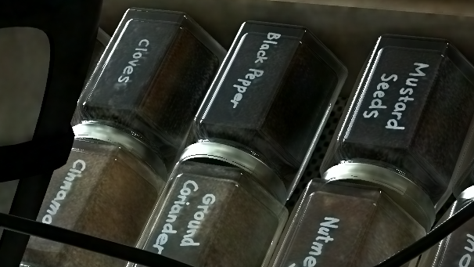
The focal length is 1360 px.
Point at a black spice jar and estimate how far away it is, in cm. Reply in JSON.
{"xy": [286, 111], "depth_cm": 75.5}
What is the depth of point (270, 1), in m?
0.776
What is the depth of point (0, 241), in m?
0.439
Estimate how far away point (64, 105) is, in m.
0.405
